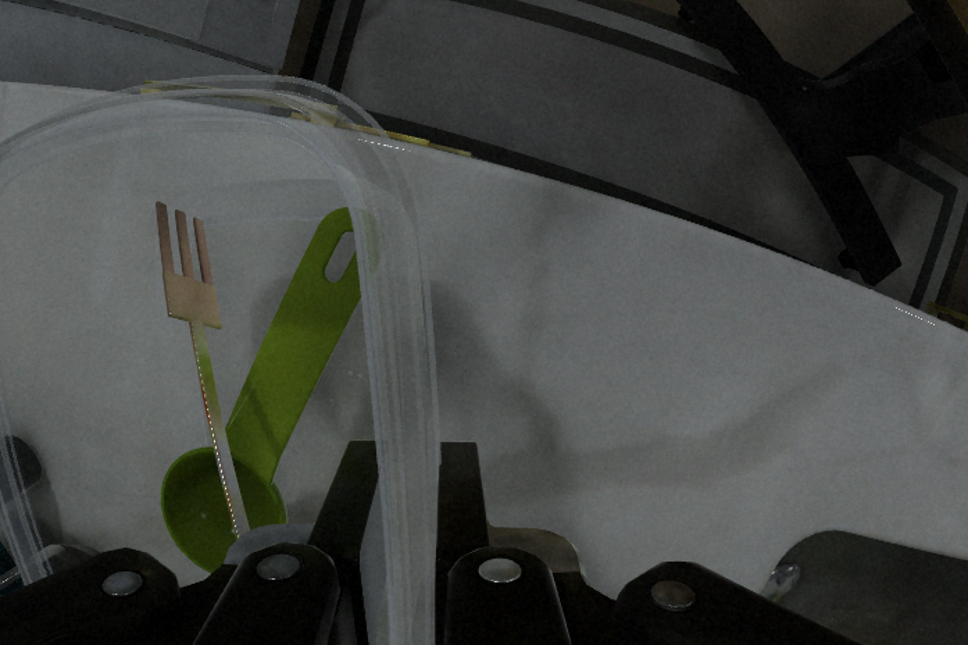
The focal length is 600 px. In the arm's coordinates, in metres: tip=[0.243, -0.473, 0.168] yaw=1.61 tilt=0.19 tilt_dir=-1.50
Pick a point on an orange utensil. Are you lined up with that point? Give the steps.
Orange utensil: pixel (189, 296)
Where the gripper would land: (481, 361)
Error right in the image ≈ -0.066 m
Error up in the image ≈ 0.030 m
Image right, in the arm's axes = (cos(yaw), sin(yaw)) = (cos(1.61), sin(1.61)) = (-0.039, 0.999)
Image up, in the arm's axes = (-sin(yaw), cos(yaw)) = (-0.999, -0.039)
Move = error right * image right + error up * image up = -0.066 * (-0.039, 0.999) + 0.030 * (-0.999, -0.039) = (-0.027, -0.067) m
Target = tip + move = (0.243, -0.473) + (-0.027, -0.067) = (0.216, -0.540) m
Distance to move = sqrt((-0.027)^2 + (-0.067)^2) = 0.072 m
Lined up (within 0.02 m)? 0.072 >= 0.02, so no
